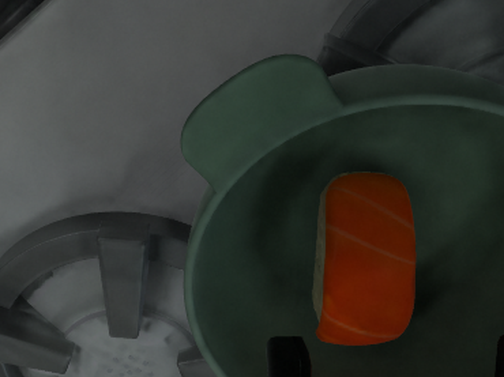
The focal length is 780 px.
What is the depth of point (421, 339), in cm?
26.6
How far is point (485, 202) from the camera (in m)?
0.25
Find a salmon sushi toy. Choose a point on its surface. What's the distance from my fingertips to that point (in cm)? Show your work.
Where the fingertips would meet: at (395, 370), depth ≈ 16.9 cm
Salmon sushi toy: at (367, 240), depth ≈ 22.4 cm
Forward = object depth - fingertip depth = 22.4 - 16.9 = 5.5 cm
Right of the fingertips ≈ 0.5 cm
Down from the fingertips ≈ -2.6 cm
Straight-line distance = √(forward² + right² + down²) = √(5.5² + 0.5² + (-2.6)²) = 6.1 cm
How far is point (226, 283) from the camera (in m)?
0.25
